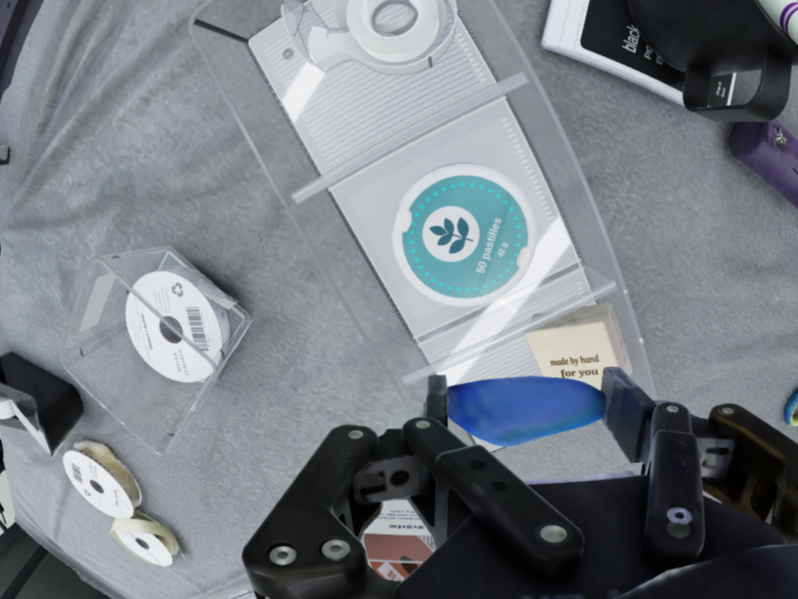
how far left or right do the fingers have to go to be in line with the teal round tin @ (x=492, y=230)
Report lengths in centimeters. 0.8 cm to the left
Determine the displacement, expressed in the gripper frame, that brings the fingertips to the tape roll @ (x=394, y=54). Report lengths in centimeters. 5.6 cm to the left, 14.3 cm up, 3.7 cm forward
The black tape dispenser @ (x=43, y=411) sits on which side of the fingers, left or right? left
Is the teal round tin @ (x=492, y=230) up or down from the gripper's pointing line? up
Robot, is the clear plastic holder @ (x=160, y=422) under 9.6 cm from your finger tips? no
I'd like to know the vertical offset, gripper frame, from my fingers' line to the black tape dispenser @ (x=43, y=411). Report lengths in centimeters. 8.4 cm down
